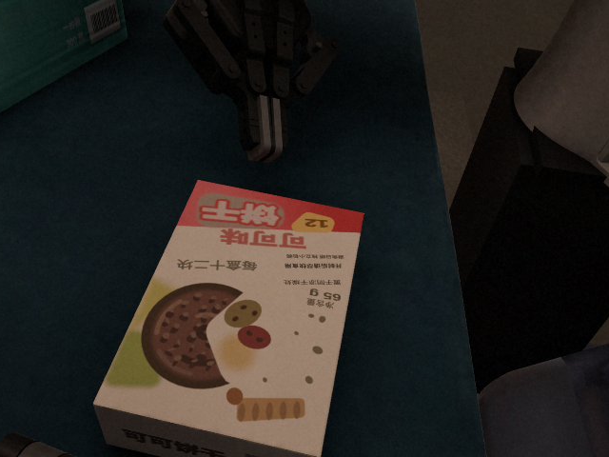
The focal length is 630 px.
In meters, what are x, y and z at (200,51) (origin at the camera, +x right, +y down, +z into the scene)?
(-0.065, -0.110, 0.388)

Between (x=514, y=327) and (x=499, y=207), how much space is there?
16.4 cm

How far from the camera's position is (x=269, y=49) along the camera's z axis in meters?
0.413

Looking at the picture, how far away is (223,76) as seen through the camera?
15.27 inches

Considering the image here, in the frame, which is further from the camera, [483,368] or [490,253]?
[483,368]

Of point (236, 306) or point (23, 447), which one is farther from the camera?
point (236, 306)

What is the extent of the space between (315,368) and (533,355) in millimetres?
439

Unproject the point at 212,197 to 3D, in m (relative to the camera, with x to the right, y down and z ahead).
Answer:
(-0.053, -0.018, 0.359)

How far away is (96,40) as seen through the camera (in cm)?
51.2

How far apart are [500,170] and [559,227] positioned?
6.6 centimetres

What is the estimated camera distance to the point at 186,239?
13.20 inches

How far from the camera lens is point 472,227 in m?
0.598

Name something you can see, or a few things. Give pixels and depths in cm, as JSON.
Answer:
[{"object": "snack box", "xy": [215, 335], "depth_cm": 29.6}]

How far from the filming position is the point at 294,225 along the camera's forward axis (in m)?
0.351

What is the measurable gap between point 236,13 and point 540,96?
248 millimetres

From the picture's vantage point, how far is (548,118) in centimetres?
48.7

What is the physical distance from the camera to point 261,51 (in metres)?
0.399
